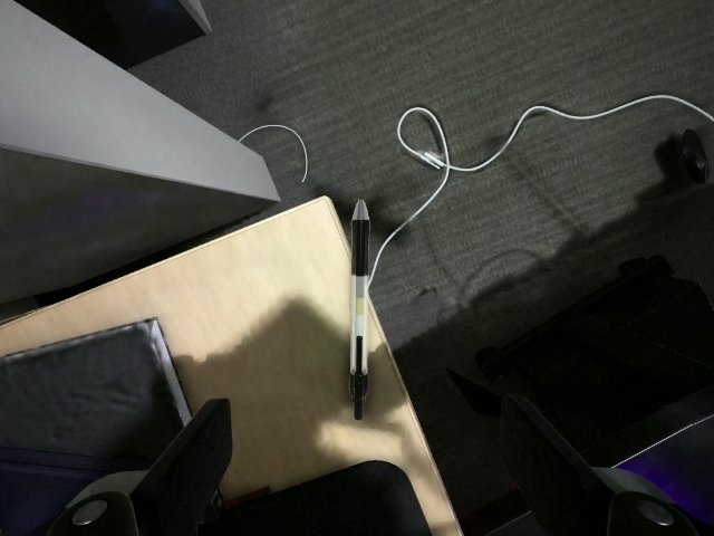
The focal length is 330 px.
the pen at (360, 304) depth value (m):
0.20
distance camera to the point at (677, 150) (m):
0.92
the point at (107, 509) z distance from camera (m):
0.06
